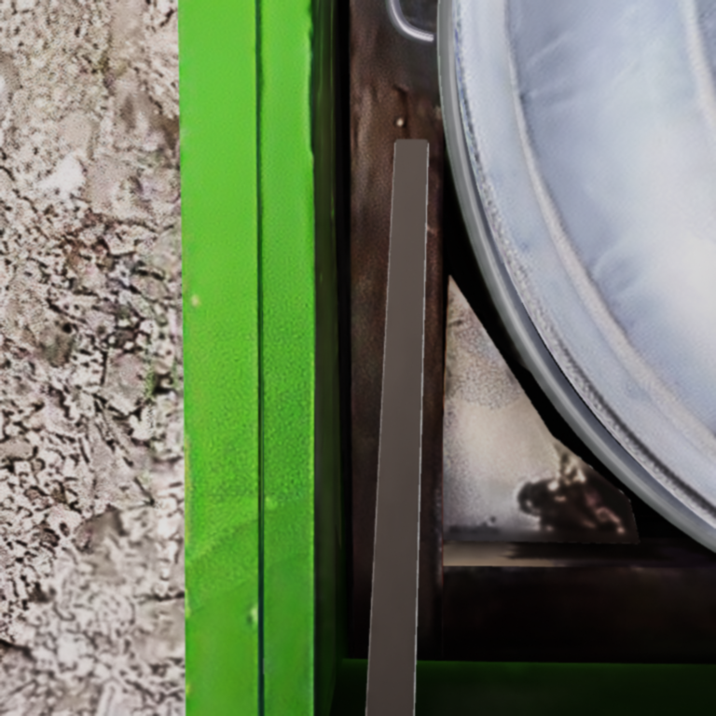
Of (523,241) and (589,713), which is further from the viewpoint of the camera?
(589,713)

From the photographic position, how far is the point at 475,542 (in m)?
0.26

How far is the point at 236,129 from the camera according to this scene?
6.82 inches

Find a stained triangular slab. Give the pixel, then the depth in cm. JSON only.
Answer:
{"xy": [488, 422], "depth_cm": 25.8}

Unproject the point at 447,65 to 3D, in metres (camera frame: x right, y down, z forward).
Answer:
(0.019, -0.063, 0.170)

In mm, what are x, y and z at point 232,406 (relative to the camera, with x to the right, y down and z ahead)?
(-28, 11, 178)

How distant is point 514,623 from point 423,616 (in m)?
0.03

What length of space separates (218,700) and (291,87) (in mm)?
140

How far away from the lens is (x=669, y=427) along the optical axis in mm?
159

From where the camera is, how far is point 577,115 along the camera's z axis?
5.90 inches

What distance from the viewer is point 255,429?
0.18 metres

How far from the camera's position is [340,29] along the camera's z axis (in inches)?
9.24

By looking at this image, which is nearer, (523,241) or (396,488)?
(396,488)

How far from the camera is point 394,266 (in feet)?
0.42

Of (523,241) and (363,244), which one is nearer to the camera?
(523,241)

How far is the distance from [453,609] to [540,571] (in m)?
0.03

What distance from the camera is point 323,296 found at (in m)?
0.20

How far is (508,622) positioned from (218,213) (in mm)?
150
